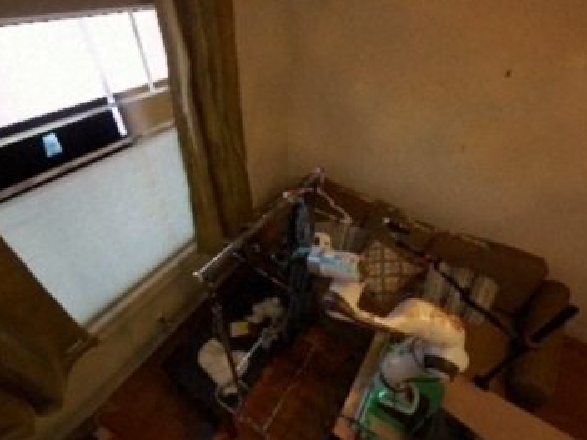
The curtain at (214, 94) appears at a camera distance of 5.3 ft.
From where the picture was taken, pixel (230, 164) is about 6.3 ft away.
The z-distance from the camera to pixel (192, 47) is 4.7 ft.
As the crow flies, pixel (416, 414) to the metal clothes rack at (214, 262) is 4.1 ft.
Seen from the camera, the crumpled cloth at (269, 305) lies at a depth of 6.8 ft.
